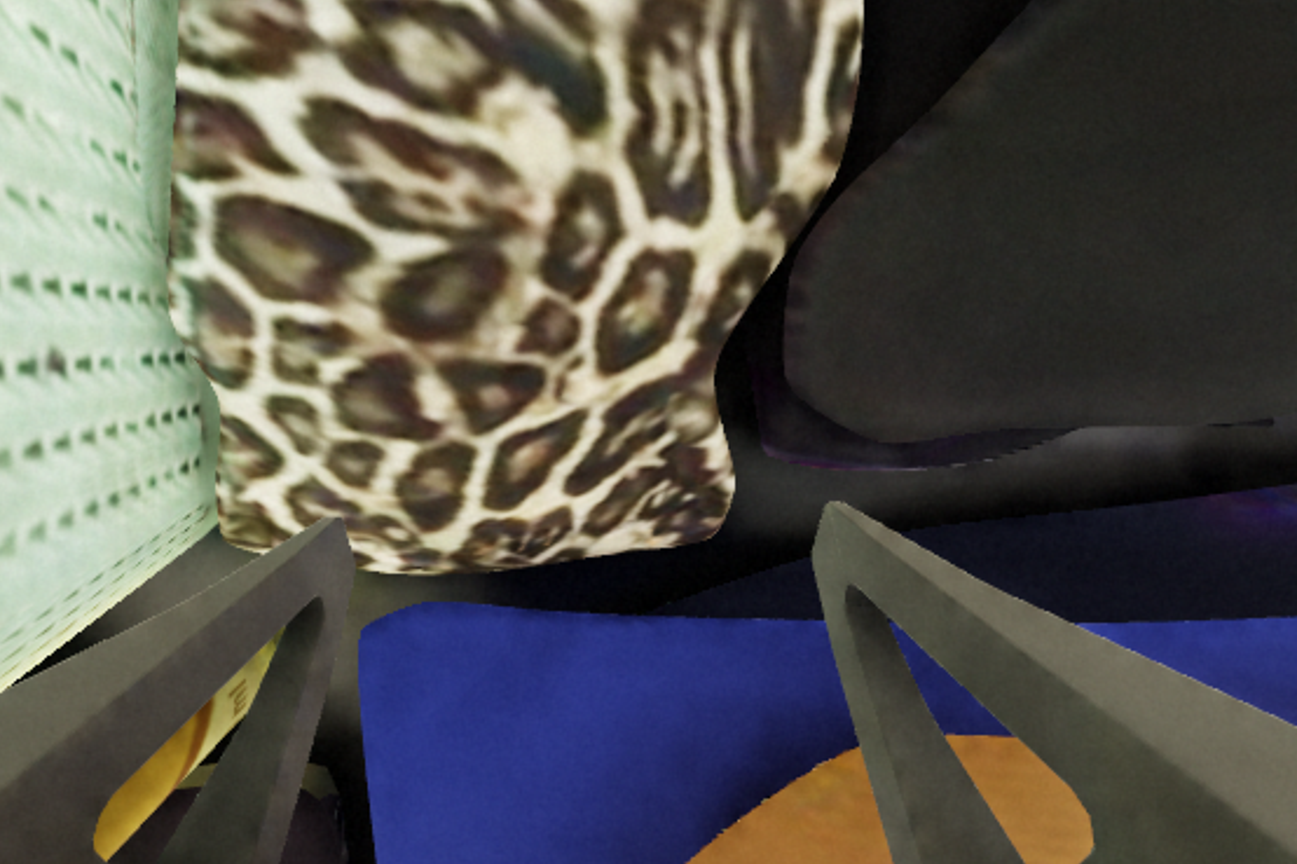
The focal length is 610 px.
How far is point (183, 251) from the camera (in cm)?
15.1
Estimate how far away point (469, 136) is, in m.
0.133
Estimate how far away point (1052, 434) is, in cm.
15.6
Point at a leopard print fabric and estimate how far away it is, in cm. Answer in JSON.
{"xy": [455, 272], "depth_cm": 13.7}
